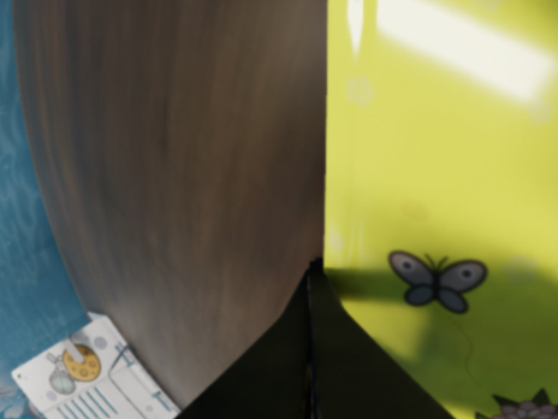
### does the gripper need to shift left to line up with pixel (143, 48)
yes

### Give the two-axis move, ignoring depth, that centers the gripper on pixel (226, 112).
left by 1.0 inches, up by 2.0 inches

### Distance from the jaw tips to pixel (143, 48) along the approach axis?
about 1.6 inches

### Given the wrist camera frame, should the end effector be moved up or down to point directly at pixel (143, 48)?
up

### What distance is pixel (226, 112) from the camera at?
about 4.1 inches

